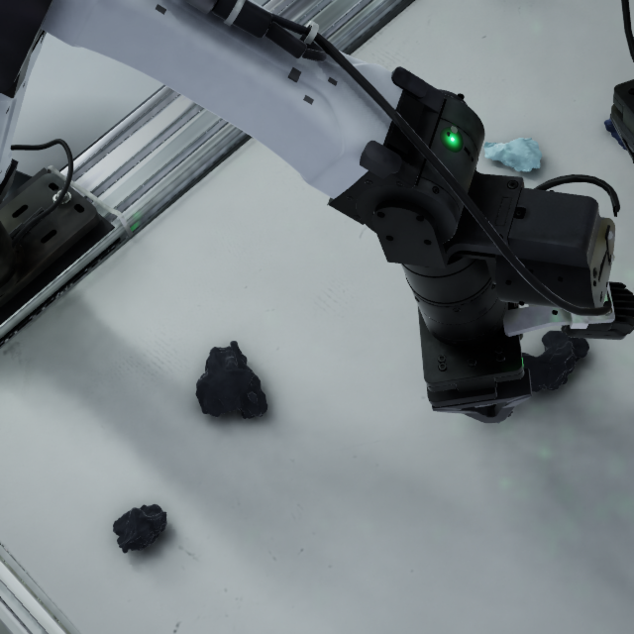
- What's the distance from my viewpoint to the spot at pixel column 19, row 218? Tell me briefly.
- Roughly 95.9 centimetres from the viewpoint.
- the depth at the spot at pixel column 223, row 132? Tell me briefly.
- That's 100.8 centimetres.
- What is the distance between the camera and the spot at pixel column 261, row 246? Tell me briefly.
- It's 95.7 centimetres away.
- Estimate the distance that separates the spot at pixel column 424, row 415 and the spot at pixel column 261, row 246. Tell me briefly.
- They're about 21.0 centimetres apart.
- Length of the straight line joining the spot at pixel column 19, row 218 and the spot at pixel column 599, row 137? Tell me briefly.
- It's about 50.0 centimetres.
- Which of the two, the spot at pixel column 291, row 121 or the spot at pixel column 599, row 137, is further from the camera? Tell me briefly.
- The spot at pixel column 599, row 137 is farther.
